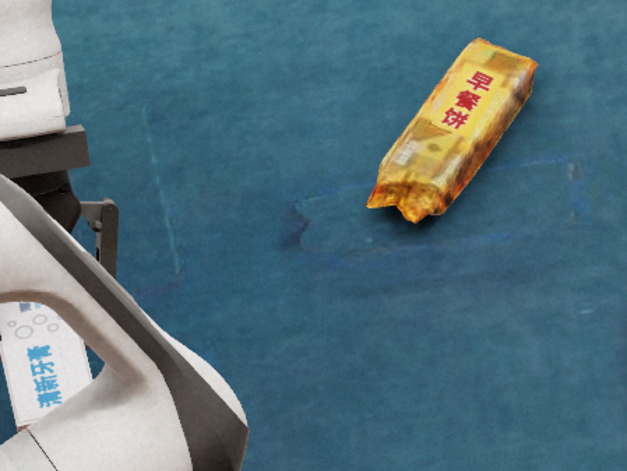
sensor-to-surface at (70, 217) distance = 207cm
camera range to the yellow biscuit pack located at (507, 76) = 240cm
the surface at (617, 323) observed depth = 225cm
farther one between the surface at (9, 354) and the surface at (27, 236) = The surface at (9, 354)
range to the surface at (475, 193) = 237cm
